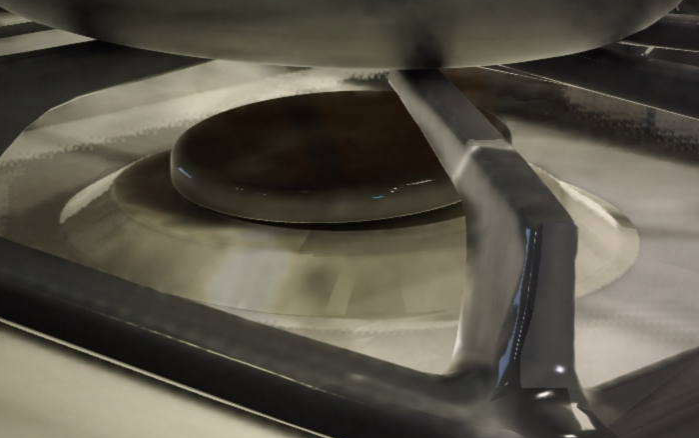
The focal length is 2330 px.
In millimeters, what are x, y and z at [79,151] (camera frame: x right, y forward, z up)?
(-56, 487, 14)

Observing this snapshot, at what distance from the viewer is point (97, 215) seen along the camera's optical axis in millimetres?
430

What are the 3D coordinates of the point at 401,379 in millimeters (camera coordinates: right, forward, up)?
(7, 298, -20)

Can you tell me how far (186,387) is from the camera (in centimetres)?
31.2

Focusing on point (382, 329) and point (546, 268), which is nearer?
point (546, 268)

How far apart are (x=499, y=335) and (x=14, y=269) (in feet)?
0.261

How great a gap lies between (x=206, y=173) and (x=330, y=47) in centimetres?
6.9

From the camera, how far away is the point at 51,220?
1.438 feet

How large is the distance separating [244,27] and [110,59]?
3.4cm

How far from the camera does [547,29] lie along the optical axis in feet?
1.212

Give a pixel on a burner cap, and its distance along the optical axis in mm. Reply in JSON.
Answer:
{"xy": [280, 174], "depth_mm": 421}

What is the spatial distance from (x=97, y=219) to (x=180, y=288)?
34mm

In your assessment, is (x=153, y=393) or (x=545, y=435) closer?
(x=545, y=435)

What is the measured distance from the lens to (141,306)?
32.2 cm

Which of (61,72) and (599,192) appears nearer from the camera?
(61,72)

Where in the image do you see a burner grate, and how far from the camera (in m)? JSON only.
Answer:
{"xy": [505, 347], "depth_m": 0.291}

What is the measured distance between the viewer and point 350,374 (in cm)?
29.9

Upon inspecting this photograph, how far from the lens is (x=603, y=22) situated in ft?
1.237

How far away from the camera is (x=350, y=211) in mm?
412
